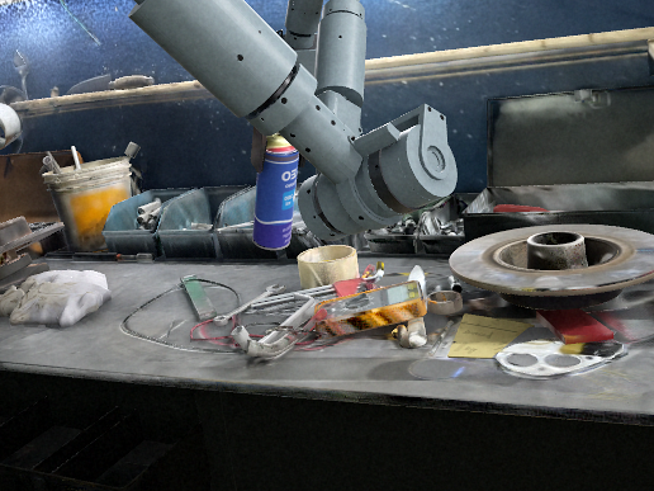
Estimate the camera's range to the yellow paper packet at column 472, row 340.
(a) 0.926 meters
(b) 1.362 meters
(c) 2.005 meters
a

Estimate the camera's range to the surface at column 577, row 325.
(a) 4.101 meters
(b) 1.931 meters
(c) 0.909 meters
c

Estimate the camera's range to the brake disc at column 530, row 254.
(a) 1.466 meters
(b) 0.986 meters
b

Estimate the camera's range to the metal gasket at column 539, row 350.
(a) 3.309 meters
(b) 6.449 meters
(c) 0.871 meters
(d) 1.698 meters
c

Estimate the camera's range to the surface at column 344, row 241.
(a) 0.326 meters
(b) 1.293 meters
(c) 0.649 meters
b

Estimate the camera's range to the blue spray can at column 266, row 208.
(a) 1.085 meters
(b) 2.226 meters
a

